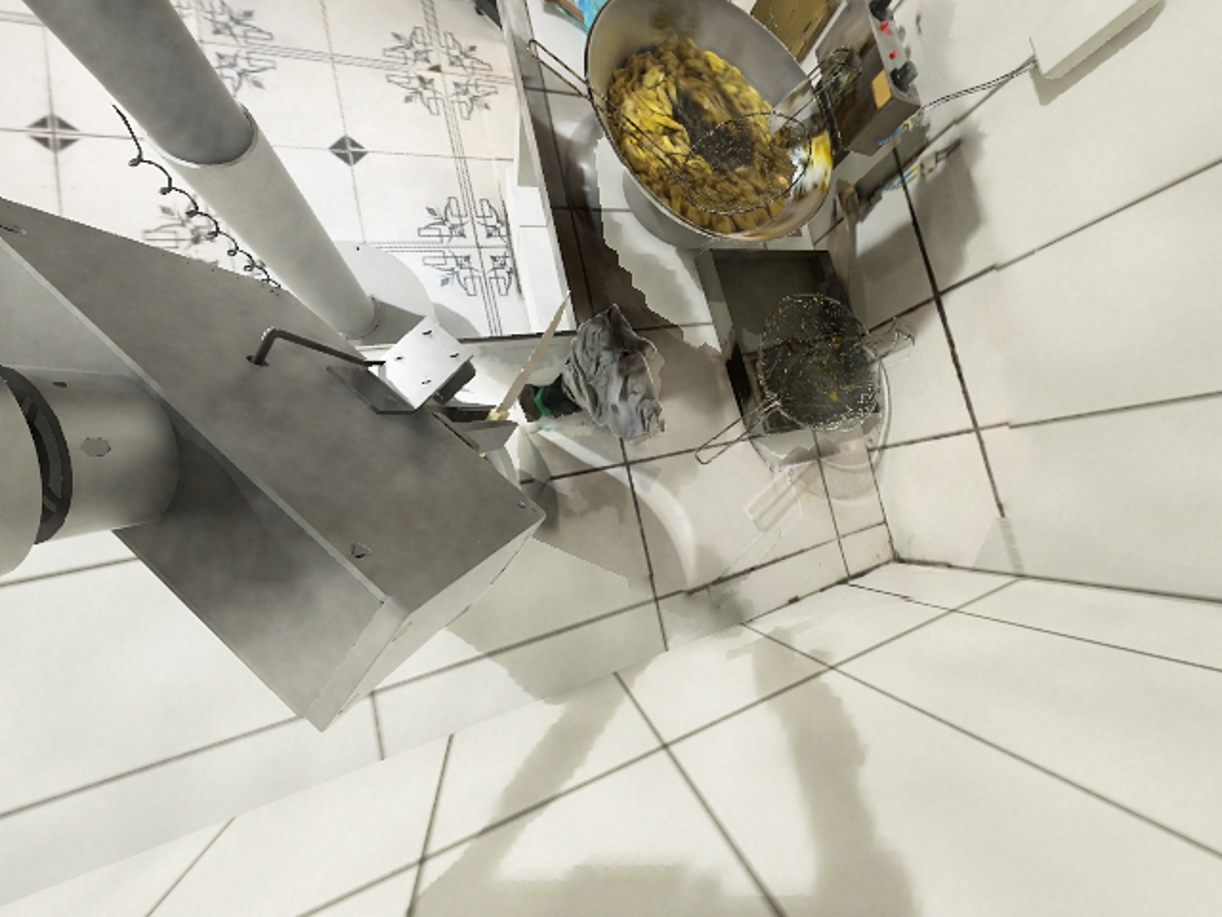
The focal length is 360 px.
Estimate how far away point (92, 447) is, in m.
0.073
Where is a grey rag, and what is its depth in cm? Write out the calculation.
Pixel: (608, 367)
Endpoints: (576, 333), (664, 429)
Apparent size = sqrt((664 - 576)^2 + (429 - 333)^2) = 130 px
Real size: about 29.6 cm
Distance from the camera = focal length * real size / apparent size = 360 * 29.6 / 130 = 82.0 cm
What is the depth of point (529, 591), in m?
0.729
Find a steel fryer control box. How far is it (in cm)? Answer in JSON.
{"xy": [879, 79], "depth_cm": 71.6}
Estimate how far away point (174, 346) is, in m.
0.096
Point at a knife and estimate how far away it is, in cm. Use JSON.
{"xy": [554, 323], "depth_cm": 22.7}
